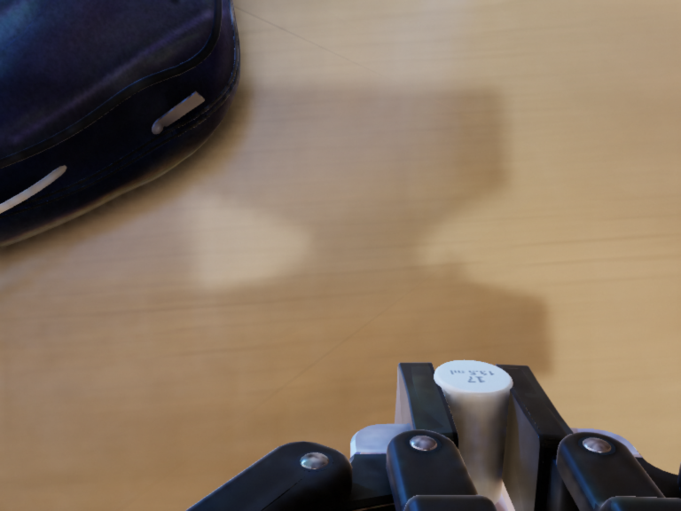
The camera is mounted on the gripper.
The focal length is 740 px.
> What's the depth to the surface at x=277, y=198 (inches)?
Close to 12.8 in.
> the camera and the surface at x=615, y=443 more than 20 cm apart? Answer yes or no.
No.
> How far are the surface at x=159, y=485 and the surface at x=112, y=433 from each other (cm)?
Best guess: 2.8 cm.
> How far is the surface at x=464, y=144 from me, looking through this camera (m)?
Looks like 0.335 m.
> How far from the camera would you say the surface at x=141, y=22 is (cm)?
Maybe 29.8 cm.
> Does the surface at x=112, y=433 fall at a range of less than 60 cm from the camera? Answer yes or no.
Yes.
